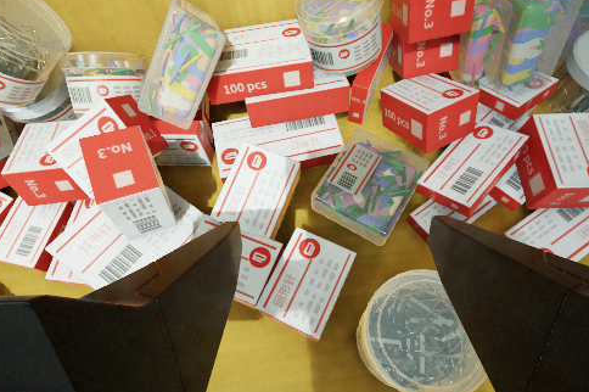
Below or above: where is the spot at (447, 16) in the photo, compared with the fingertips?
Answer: above
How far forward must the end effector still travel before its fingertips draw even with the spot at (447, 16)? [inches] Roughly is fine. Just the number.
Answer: 6
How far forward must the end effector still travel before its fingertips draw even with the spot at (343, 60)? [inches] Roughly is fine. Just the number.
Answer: 6
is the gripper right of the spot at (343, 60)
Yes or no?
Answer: no
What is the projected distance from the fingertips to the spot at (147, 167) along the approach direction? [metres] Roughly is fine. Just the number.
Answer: 0.06
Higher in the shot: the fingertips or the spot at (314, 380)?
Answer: the fingertips
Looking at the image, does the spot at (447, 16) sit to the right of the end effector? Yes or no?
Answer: yes
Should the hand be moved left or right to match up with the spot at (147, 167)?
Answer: left
